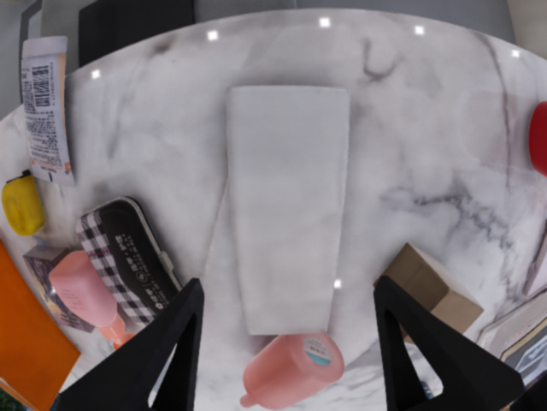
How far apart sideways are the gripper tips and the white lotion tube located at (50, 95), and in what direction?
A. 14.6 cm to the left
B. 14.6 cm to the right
A
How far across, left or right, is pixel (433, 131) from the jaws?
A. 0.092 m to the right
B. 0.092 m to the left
A
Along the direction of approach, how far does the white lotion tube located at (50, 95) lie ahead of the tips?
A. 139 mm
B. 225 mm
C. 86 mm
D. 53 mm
D
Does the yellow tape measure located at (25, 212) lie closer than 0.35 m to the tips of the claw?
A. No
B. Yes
B
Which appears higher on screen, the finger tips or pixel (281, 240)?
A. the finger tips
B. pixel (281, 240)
B
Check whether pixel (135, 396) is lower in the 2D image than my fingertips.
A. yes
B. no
A
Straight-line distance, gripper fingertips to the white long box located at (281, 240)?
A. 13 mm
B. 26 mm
B
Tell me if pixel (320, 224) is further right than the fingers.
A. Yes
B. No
A
